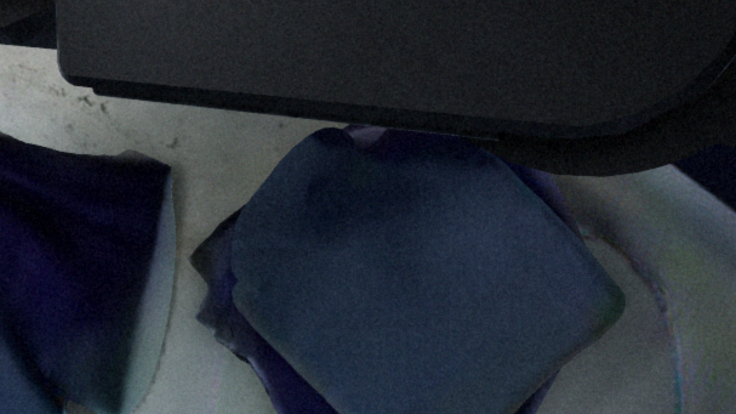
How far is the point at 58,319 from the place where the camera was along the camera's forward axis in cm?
56.0

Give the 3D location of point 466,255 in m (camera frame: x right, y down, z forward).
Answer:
(0.054, 0.027, 0.554)

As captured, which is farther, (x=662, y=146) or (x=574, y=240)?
(x=574, y=240)

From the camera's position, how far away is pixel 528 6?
0.20 m

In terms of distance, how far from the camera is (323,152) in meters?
0.57

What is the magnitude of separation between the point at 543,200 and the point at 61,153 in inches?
11.66

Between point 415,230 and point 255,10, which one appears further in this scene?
point 415,230

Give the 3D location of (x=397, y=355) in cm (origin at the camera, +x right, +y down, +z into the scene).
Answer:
(1.6, 8.0, 53.6)

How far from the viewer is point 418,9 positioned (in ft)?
0.70

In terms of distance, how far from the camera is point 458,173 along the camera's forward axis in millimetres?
569

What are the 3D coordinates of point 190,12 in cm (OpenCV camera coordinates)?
(-4.1, -4.5, 23.2)

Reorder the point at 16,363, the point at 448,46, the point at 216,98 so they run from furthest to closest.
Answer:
the point at 16,363, the point at 216,98, the point at 448,46

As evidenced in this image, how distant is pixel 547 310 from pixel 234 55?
357 mm

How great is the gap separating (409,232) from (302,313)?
2.95 inches

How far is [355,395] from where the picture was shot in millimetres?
529

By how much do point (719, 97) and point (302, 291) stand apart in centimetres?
35.7

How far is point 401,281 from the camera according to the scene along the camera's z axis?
1.803 ft

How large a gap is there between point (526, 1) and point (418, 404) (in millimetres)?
356

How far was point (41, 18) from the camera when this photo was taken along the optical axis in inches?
11.71

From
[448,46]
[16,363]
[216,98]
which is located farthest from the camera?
[16,363]

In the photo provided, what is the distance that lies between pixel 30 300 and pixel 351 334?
183 millimetres

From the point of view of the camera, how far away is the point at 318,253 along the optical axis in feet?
1.81

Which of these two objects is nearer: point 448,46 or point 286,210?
point 448,46
